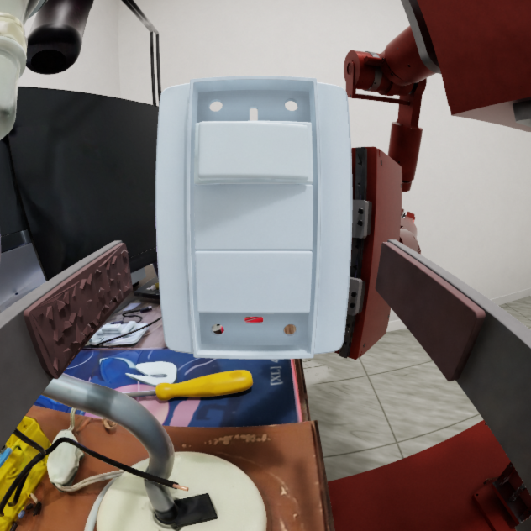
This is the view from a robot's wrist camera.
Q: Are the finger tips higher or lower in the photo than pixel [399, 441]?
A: higher
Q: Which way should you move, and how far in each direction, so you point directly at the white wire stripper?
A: 122 mm left and 198 mm down
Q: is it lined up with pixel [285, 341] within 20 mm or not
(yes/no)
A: no
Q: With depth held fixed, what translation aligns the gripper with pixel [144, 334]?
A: 188 mm left and 226 mm down
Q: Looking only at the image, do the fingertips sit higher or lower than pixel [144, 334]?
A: higher
